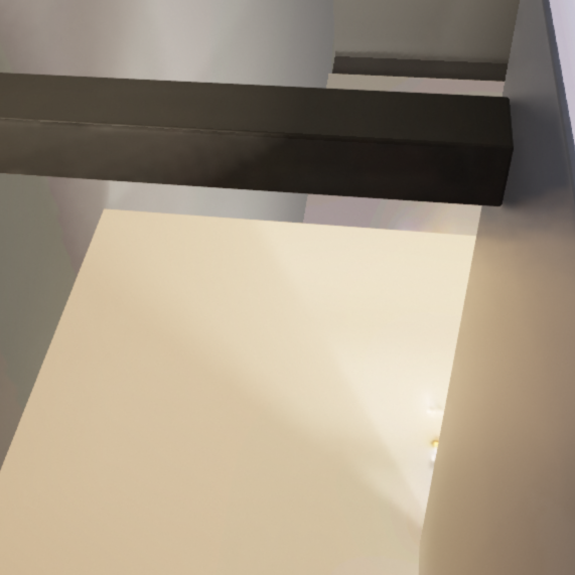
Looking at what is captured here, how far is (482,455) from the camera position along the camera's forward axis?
580 millimetres

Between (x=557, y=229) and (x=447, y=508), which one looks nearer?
(x=557, y=229)

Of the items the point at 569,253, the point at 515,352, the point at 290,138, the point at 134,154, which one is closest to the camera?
the point at 569,253

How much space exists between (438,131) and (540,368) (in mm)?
205

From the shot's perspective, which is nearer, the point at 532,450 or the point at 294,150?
the point at 532,450

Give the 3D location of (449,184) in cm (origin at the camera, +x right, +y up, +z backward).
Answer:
(11.9, 7.6, -53.6)

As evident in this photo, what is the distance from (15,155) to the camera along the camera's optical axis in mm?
583

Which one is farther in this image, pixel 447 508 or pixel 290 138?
pixel 447 508

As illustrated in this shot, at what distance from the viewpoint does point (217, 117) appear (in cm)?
53.9

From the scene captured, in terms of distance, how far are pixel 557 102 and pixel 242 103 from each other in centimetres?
25.4

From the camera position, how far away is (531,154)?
435 mm

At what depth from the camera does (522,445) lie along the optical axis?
1.374ft

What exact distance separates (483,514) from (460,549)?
15.7 cm

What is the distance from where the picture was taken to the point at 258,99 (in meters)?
0.550

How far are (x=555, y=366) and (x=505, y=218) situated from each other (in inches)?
8.11

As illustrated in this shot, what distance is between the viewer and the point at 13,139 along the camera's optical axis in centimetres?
56.9

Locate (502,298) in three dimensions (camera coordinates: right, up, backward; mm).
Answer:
(151, -7, -518)

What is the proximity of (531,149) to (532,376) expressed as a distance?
13.6cm

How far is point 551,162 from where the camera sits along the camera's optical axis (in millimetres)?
375

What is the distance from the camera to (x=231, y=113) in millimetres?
541

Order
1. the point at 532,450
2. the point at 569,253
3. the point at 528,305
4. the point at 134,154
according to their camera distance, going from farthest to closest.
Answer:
the point at 134,154 > the point at 528,305 > the point at 532,450 > the point at 569,253

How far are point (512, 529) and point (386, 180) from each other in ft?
0.810

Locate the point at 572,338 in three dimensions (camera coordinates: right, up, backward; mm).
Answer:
(121, -21, -315)
